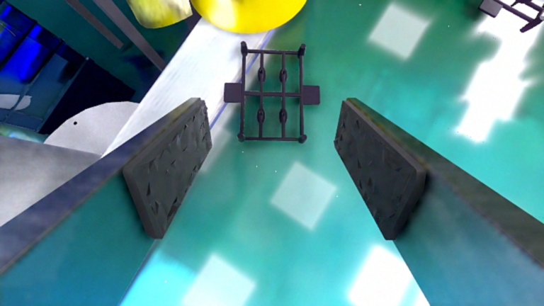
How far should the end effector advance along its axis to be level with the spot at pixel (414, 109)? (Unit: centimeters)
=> I'd say 5 centimeters.
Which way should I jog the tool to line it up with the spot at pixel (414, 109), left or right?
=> Right.
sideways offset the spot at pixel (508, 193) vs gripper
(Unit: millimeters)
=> Looks like 149 millimeters right.
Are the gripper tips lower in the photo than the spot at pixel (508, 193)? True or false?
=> False.
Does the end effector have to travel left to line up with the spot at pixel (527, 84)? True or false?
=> False.
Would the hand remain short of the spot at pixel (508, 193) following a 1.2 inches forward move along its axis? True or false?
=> False.
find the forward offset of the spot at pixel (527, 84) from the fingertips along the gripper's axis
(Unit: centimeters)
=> Around 6 centimeters to go.
